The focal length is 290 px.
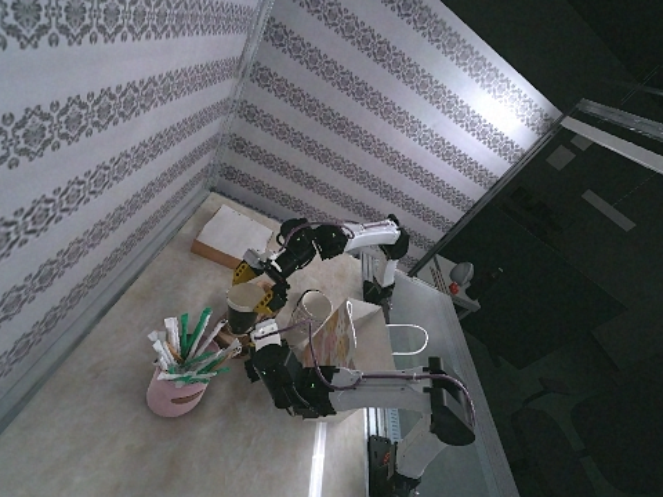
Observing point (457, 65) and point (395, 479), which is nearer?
point (395, 479)

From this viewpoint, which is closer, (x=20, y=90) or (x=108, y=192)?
(x=20, y=90)

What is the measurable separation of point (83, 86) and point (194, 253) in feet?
1.95

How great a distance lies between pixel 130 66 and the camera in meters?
0.48

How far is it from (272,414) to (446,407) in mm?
463

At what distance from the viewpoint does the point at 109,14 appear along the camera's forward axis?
0.40 m

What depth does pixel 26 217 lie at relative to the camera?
43.2 cm

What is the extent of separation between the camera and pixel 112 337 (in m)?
0.69

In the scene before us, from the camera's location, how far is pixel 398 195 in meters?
1.22

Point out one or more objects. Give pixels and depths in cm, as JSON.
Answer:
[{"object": "brown napkin holder", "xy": [207, 250], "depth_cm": 93.8}, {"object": "stacked paper cup", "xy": [312, 307], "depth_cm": 84.2}, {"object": "paper napkin", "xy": [243, 236], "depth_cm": 104.8}]

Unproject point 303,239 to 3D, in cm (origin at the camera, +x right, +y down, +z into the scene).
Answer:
(-5.6, -2.1, 66.9)

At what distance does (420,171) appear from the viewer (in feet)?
3.77

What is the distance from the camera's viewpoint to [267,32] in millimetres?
919

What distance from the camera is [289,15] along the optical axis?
34.90 inches

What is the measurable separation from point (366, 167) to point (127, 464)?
3.515ft

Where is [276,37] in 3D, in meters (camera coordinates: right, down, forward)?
(-0.159, -0.664, 0.925)

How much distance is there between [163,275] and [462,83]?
112.3 centimetres

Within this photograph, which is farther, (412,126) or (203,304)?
(412,126)
